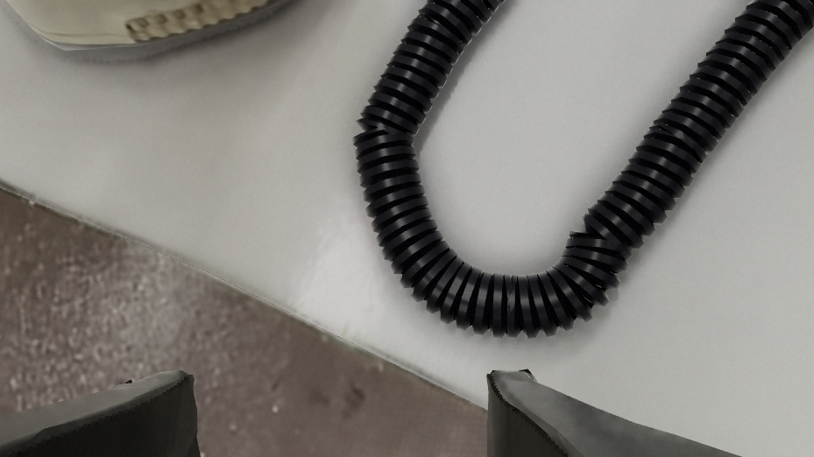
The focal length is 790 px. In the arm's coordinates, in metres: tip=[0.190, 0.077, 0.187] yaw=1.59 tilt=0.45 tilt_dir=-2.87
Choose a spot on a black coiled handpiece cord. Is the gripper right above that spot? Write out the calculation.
Black coiled handpiece cord: at (611, 220)
Where the gripper would land: (428, 372)
Gap right in the picture ~ 0.045 m
Gap up in the picture ~ 0.036 m
Picture right, in the arm's axes = (cos(yaw), sin(yaw)) = (cos(1.59), sin(1.59)) = (-0.019, 1.000)
Picture up, in the arm's axes = (-sin(yaw), cos(yaw)) = (-1.000, -0.019)
Move = gap right * picture right + gap up * picture up = 0.045 * (-0.019, 1.000) + 0.036 * (-1.000, -0.019) = (-0.037, 0.044) m
New position = tip + move = (0.190, 0.077) + (-0.037, 0.044) = (0.153, 0.121) m
Distance to move = sqrt((-0.037)**2 + 0.044**2) = 0.057 m
Lined up (within 0.02 m)? 0.057 >= 0.02, so no
